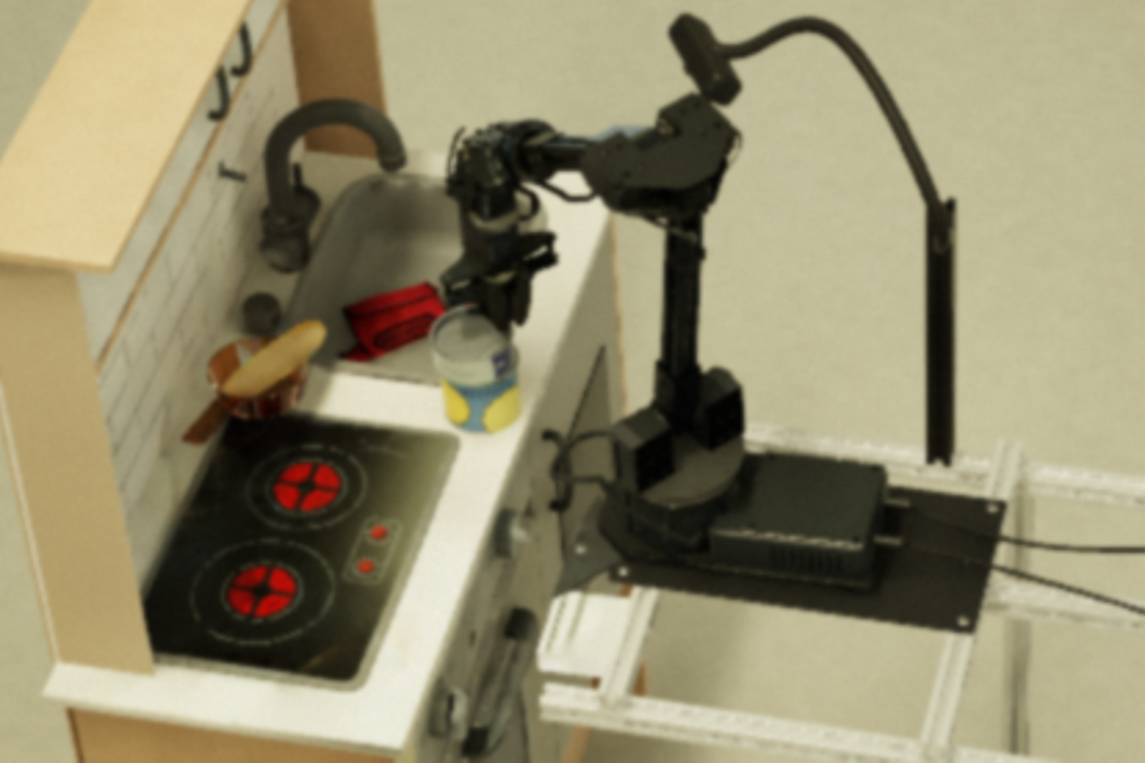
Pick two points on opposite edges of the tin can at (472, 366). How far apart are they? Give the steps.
Actual size ~ 6.0 cm
Edge pixels: (437, 372), (513, 361)
Size in pixels = sqrt((513 - 437)**2 + (372 - 361)**2) = 77 px
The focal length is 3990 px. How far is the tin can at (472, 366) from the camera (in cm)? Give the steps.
Distance = focal length * actual size / size in pixels = 3990 * 6.0 / 77 = 310.9 cm
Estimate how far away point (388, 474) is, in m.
3.124
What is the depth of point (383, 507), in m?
3.097
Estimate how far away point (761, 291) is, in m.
4.282
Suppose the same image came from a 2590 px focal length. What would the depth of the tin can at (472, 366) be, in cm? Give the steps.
Distance = focal length * actual size / size in pixels = 2590 * 6.0 / 77 = 201.8 cm
